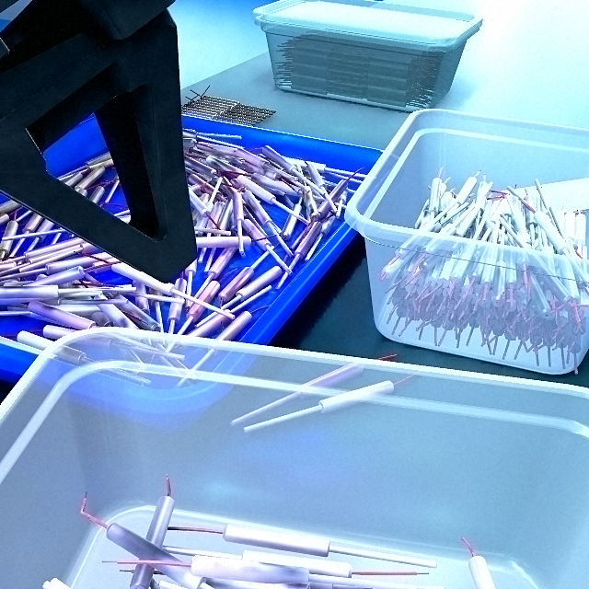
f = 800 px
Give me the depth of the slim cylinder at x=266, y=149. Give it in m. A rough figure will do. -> About 0.54 meters.
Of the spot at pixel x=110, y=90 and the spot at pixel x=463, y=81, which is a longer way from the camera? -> I think the spot at pixel x=463, y=81.
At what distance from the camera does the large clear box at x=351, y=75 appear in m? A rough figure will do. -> That's 0.73 meters.
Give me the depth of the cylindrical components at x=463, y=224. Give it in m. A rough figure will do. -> I'd say 0.43 meters.
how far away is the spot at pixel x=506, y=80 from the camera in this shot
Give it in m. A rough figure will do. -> It's 0.85 meters away.
